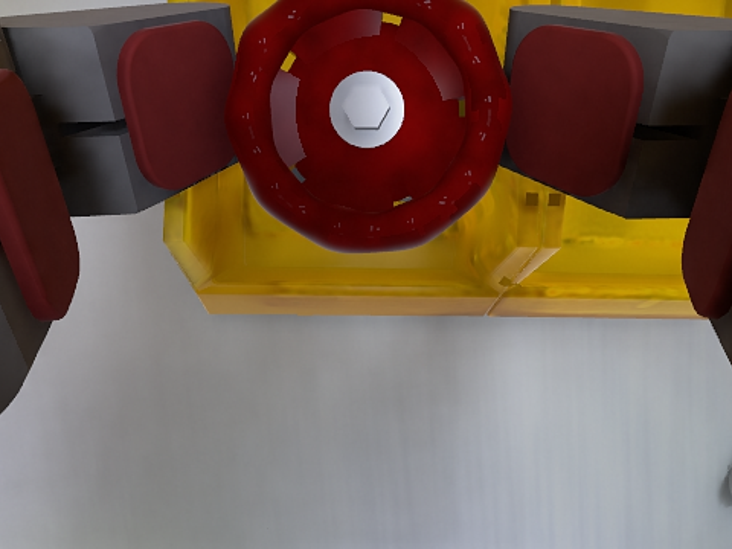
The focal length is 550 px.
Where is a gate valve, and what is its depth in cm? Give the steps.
Location: (449, 104)
Edge pixels: (226, 126), (509, 126)
Size in the image = 509 - 226 = 283 px
True size ≈ 6.0 cm
Depth = focal length * true size / size in the image = 550 * 6.0 / 283 = 11.7 cm
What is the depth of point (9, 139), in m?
0.065
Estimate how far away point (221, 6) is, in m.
0.120
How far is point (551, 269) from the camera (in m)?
0.263
